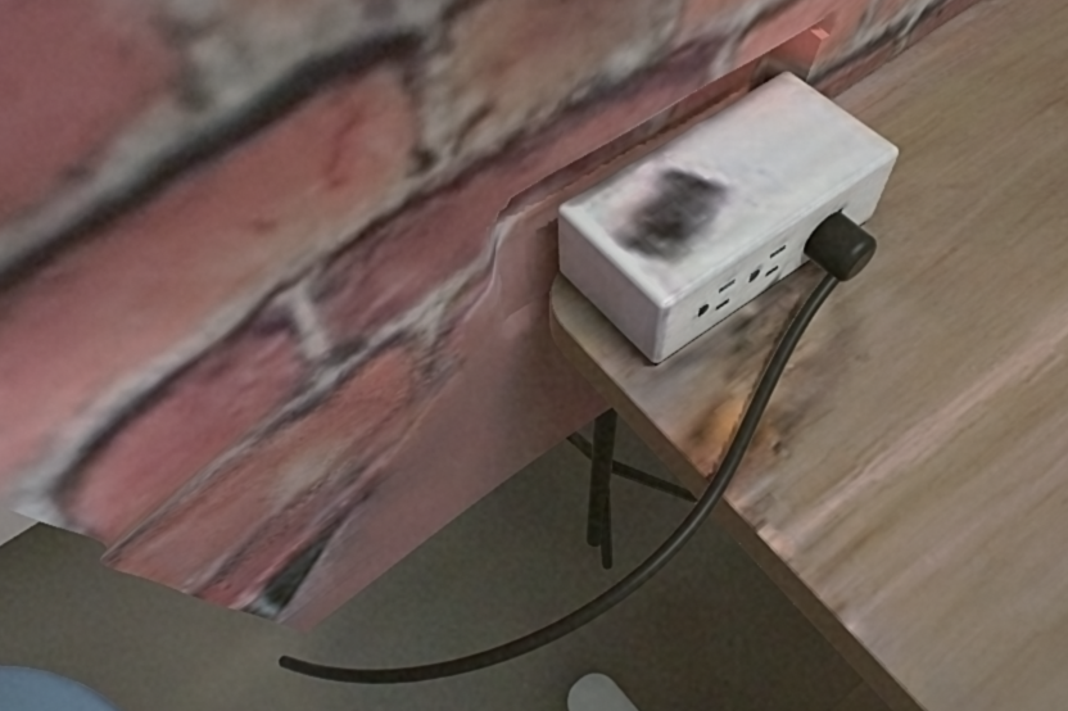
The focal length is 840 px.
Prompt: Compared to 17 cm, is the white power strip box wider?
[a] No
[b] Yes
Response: [a] No

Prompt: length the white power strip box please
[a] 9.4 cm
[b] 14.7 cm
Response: [b] 14.7 cm

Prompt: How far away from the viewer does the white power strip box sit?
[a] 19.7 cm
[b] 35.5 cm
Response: [b] 35.5 cm

